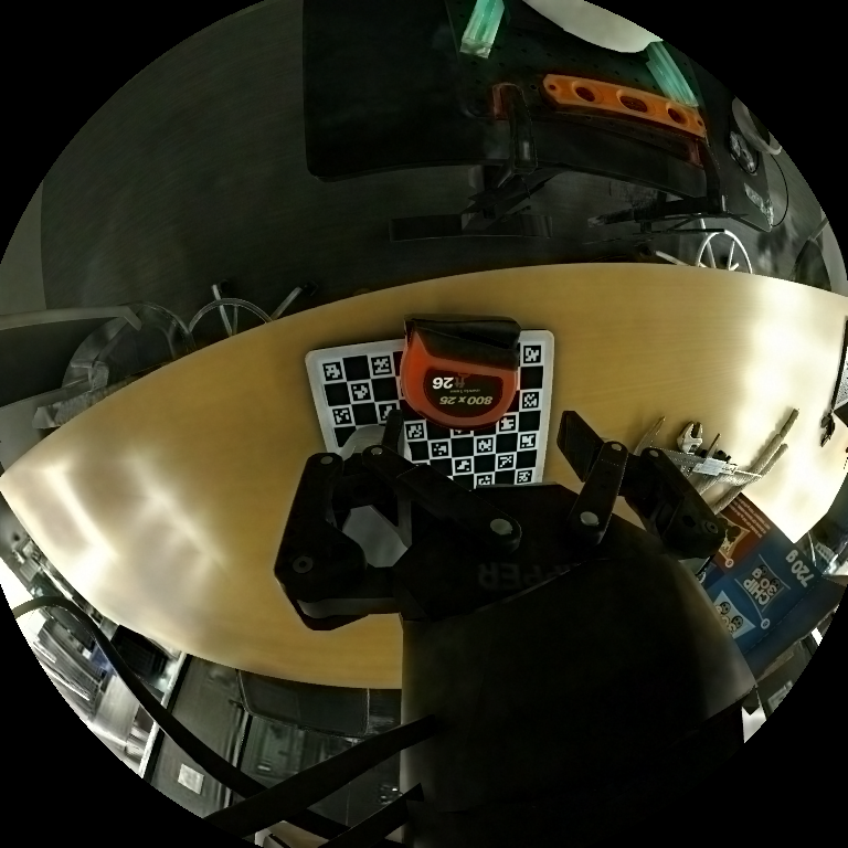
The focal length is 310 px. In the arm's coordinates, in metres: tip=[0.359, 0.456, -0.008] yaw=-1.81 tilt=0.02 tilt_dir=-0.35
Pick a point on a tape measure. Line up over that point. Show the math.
Tape measure: at (467, 388)
Spot straight below the gripper: (473, 393)
Offset right in the image ≈ -0.004 m
Offset up in the image ≈ 0.003 m
Image right, in the arm's axes = (cos(yaw), sin(yaw)) = (cos(-1.81), sin(-1.81)) = (-0.237, -0.972)
Image up, in the arm's axes = (-sin(yaw), cos(yaw)) = (0.972, -0.237)
Move = offset right × image right + offset up × image up = -0.004 × (-0.237, -0.972) + 0.003 × (0.972, -0.237) = (0.004, 0.003) m
Target = tip + move = (0.359, 0.456) + (0.004, 0.003) = (0.363, 0.459) m
Length of the move = √(0.004² + 0.003²) = 0.005 m
Lined up before the move (within 0.02 m)? 0.005 < 0.02, so yes
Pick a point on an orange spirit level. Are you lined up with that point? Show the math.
Orange spirit level: at (570, 102)
Spot straight below the gripper: (473, 393)
Offset right in the image ≈ 0.090 m
Offset up in the image ≈ 0.251 m
Image right, in the arm's axes = (cos(yaw), sin(yaw)) = (cos(-1.81), sin(-1.81)) = (-0.237, -0.972)
Image up, in the arm's axes = (-sin(yaw), cos(yaw)) = (0.972, -0.237)
Move = offset right × image right + offset up × image up = 0.090 × (-0.237, -0.972) + 0.251 × (0.972, -0.237) = (0.223, -0.147) m
Target = tip + move = (0.359, 0.456) + (0.223, -0.147) = (0.582, 0.309) m
Length of the move = √(0.223² + (-0.147)²) = 0.267 m
Lined up (within 0.02 m)? 0.267 ≥ 0.02, so no
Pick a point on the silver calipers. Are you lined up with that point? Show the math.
Silver calipers: at (708, 457)
Spot straight below the gripper: (473, 393)
Offset right in the image ≈ 0.327 m
Offset up in the image ≈ -0.088 m
Image right, in the arm's axes = (cos(yaw), sin(yaw)) = (cos(-1.81), sin(-1.81)) = (-0.237, -0.972)
Image up, in the arm's axes = (-sin(yaw), cos(yaw)) = (0.972, -0.237)
Move = offset right × image right + offset up × image up = 0.327 × (-0.237, -0.972) + (-0.088) × (0.972, -0.237) = (-0.163, -0.297) m
Target = tip + move = (0.359, 0.456) + (-0.163, -0.297) = (0.196, 0.159) m
Length of the move = √((-0.163)² + (-0.297)²) = 0.339 m
Lined up (within 0.02 m)? 0.339 ≥ 0.02, so no
